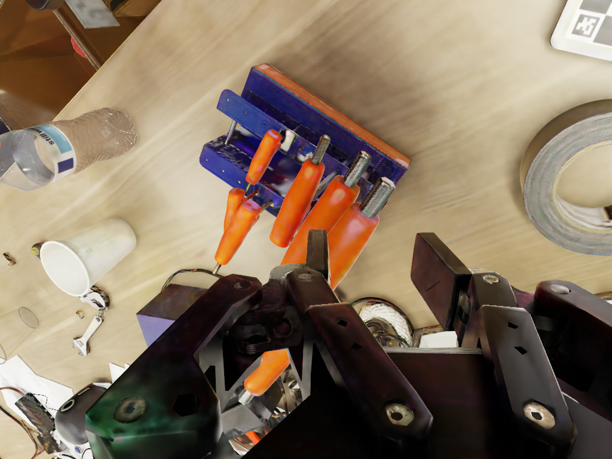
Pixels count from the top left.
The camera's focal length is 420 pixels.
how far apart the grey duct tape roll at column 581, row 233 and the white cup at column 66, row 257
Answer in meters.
Around 0.654 m, point to point.

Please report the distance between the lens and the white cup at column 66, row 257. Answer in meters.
Looks like 0.625 m.

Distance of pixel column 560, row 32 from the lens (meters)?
It's 0.337 m away.

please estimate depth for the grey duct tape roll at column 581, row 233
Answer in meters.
0.370 m, roughly.

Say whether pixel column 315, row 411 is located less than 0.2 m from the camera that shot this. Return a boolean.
True

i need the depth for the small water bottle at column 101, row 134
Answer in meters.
That's 0.509 m.

